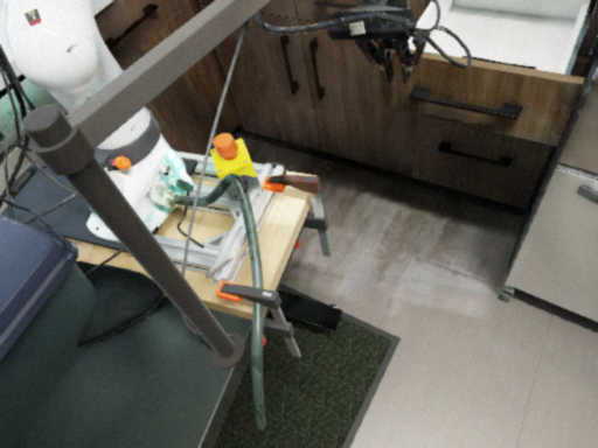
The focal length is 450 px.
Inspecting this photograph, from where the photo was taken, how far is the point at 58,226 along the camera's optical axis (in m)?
0.85

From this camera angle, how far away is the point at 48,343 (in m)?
0.69

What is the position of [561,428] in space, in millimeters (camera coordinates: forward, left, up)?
(1187, -699, -546)

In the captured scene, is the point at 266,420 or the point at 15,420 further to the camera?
the point at 266,420

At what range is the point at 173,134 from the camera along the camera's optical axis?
1.65 m

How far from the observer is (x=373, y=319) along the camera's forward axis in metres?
1.45

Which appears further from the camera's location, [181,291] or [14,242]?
[14,242]

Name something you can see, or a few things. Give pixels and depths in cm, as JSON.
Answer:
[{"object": "drawer", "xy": [471, 153], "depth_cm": 141.7}]

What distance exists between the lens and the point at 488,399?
1256mm

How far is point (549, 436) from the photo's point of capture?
3.873 feet

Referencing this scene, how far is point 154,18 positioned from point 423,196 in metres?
1.12

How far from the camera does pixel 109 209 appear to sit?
404 millimetres

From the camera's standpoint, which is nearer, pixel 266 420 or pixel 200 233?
pixel 200 233

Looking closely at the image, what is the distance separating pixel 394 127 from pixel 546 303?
2.415 feet

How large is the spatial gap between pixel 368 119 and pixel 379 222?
382 mm

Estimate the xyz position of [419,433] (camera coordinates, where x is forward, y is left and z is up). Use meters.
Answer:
(1.236, -0.336, -0.582)

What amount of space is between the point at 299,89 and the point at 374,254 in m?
0.65

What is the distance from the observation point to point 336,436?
126.0cm
